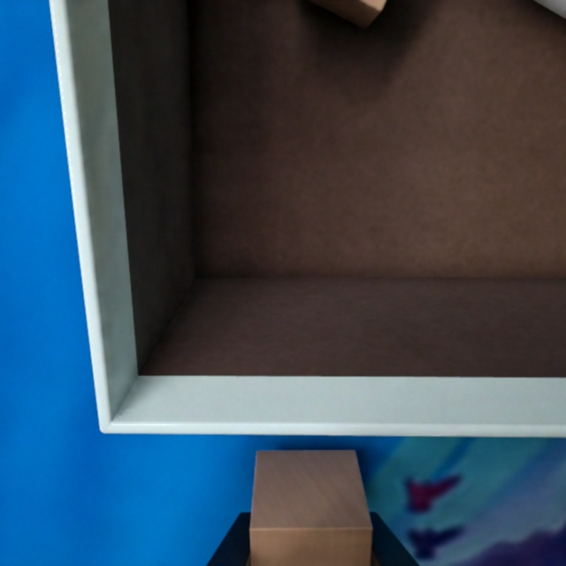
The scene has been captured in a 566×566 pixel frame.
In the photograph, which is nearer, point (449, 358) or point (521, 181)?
point (449, 358)

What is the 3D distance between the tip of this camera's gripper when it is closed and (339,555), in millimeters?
20

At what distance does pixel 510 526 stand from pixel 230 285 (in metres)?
0.126

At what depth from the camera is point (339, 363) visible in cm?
9.0

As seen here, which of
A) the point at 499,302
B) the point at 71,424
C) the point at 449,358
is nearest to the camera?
the point at 449,358

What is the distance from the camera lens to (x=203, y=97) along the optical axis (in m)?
0.124

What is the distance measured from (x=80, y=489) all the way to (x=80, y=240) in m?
0.129

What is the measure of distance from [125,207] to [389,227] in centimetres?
7.8

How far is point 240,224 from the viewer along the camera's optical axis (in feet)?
0.440

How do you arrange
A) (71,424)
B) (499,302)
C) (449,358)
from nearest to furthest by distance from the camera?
(449,358), (499,302), (71,424)

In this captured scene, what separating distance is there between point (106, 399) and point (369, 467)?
112mm

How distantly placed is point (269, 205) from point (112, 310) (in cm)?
6.8

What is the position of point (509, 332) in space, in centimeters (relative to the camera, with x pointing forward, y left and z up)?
(10.4, -4.7, -1.0)

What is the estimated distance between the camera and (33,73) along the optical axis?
12.4cm

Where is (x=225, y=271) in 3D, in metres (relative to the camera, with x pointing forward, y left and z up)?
(0.138, 0.016, 0.003)

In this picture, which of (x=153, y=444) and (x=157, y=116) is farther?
(x=153, y=444)

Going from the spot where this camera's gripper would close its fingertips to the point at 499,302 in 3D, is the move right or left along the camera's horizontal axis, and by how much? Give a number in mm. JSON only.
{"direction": "right", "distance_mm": 47}

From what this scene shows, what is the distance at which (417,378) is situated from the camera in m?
0.086

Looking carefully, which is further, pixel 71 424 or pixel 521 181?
pixel 71 424

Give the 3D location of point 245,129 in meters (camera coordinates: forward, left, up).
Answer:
(0.127, 0.010, 0.039)

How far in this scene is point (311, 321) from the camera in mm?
109

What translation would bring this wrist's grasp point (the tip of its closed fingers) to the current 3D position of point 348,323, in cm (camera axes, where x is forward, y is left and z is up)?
(-3.0, -0.9, 5.9)

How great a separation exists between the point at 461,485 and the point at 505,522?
22 mm

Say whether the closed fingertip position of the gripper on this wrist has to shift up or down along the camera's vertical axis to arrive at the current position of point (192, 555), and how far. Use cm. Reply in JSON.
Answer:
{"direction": "down", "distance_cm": 2.6}

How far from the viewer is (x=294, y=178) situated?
130 mm

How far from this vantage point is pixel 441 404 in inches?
3.07

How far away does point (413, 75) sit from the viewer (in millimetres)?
123
